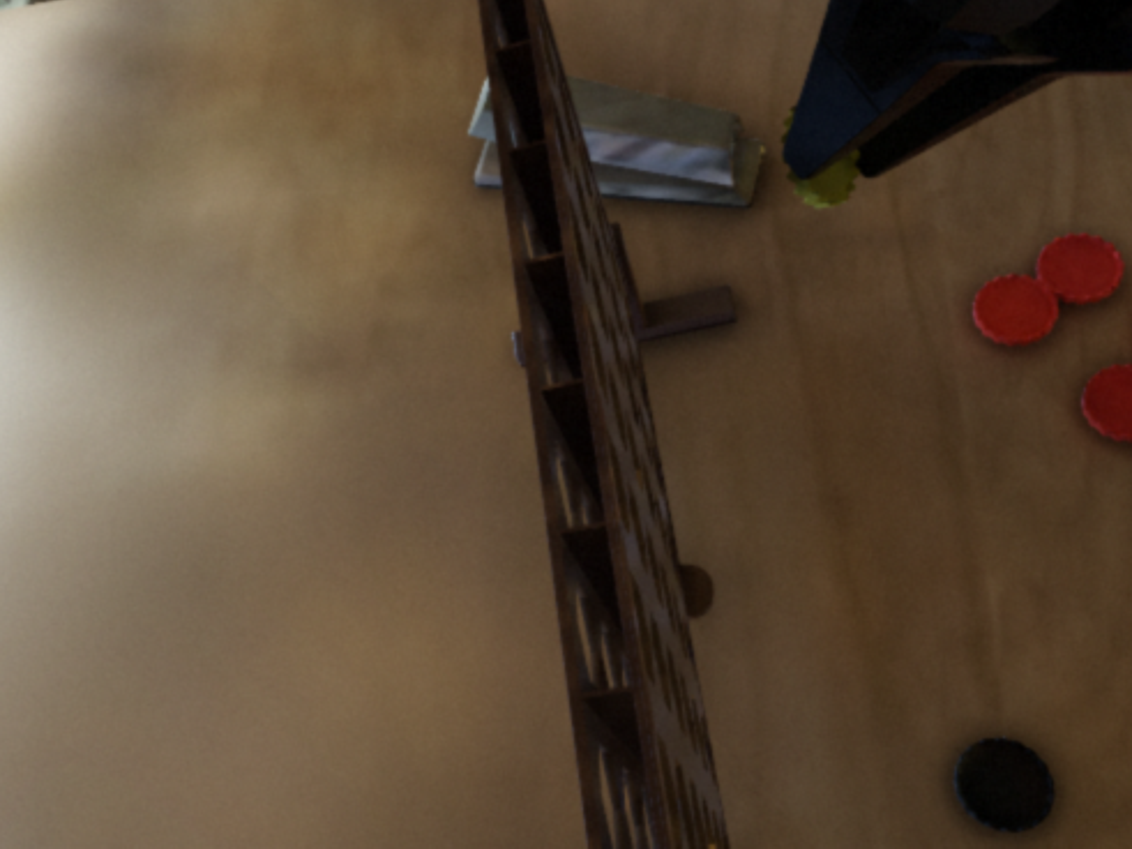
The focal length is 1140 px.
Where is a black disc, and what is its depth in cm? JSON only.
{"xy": [983, 783], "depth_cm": 41.0}
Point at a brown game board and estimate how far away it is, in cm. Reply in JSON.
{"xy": [579, 310], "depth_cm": 26.5}
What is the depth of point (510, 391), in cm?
54.2
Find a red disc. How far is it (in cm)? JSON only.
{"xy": [1068, 261], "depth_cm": 48.4}
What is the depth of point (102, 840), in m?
0.504
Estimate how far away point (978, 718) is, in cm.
42.3
